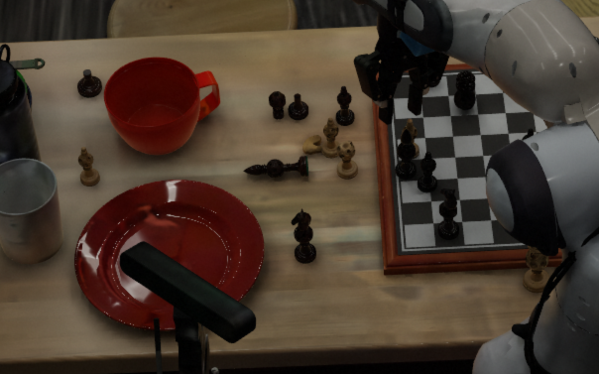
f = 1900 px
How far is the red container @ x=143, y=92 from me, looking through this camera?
around 9.1 ft
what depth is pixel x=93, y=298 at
around 8.3 ft
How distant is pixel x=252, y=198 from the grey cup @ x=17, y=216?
around 1.1 ft
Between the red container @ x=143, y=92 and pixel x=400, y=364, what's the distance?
around 1.9 ft
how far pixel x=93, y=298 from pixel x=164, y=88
around 1.3 ft
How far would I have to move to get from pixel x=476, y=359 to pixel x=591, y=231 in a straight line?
around 1.0 ft
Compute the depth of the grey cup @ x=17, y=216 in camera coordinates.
around 8.3 ft
